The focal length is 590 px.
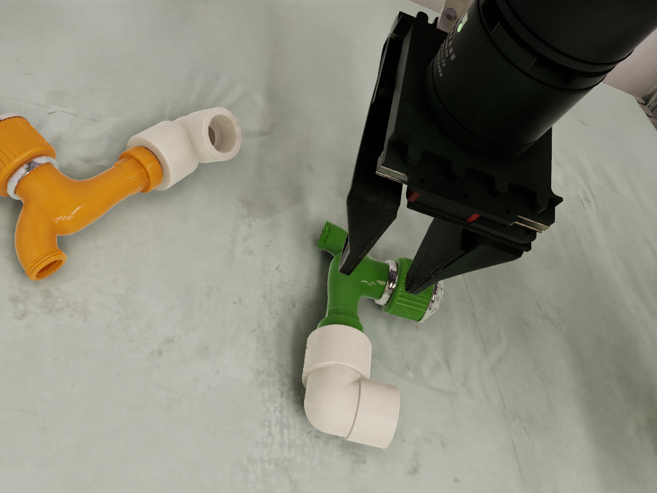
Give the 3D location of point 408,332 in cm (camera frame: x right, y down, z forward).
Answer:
(5.2, 5.7, 38.6)

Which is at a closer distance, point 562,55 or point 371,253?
point 562,55

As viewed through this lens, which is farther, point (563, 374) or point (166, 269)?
point (563, 374)

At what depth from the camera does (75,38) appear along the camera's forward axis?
0.429 meters

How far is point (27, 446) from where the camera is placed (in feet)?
0.822

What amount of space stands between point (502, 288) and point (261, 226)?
0.198 metres

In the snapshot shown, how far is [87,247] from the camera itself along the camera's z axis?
324 millimetres

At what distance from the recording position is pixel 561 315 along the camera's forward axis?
18.46 inches

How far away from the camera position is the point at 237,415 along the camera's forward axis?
300 millimetres

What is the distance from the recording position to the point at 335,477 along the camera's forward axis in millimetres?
301

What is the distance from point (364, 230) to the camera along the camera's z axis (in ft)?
0.899

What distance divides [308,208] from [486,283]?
0.150m

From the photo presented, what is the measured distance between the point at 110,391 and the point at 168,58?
0.927 ft

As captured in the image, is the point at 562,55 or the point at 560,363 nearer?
the point at 562,55

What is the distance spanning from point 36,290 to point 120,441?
0.293 feet

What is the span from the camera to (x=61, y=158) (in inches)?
13.99

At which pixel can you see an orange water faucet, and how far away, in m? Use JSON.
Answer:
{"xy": [37, 185], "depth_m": 0.303}

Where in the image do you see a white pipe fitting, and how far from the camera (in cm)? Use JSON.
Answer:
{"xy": [367, 421], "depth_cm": 28.9}

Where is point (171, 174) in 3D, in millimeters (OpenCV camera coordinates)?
(-93, -43, 351)
